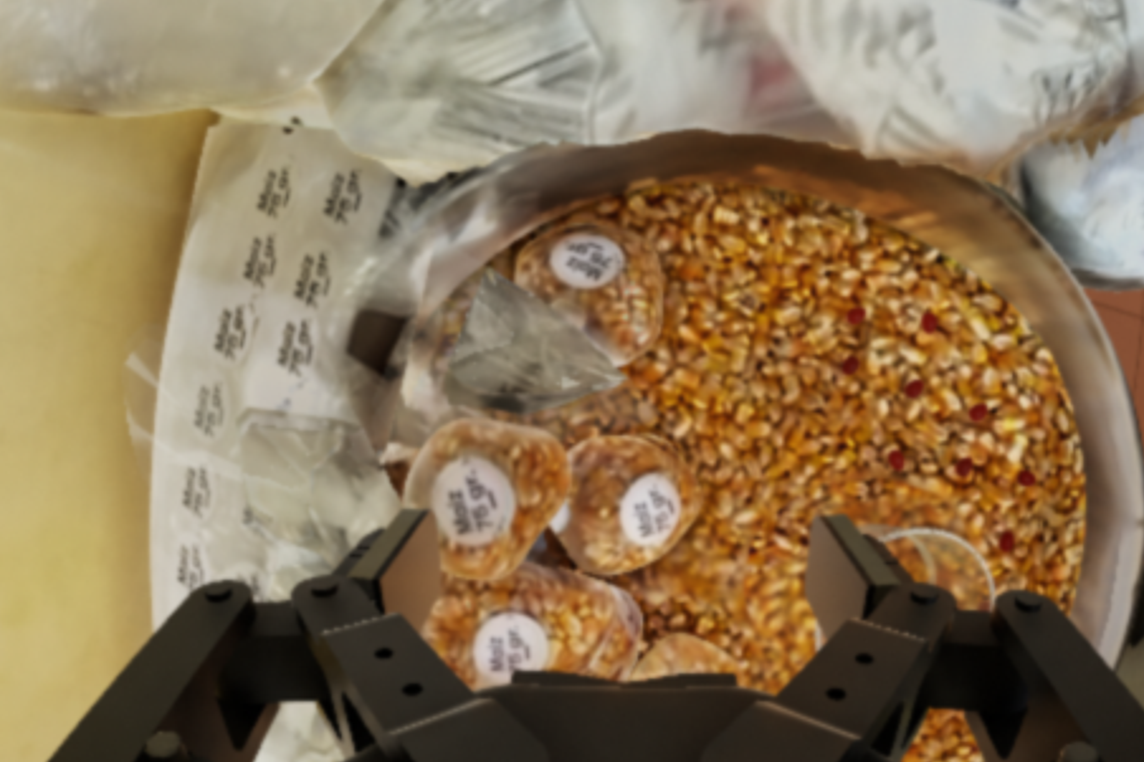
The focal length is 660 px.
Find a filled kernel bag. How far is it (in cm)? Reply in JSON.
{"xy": [446, 355], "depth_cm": 24.4}
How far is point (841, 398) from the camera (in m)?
0.296
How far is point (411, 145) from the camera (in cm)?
18.2
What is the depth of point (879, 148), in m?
0.175
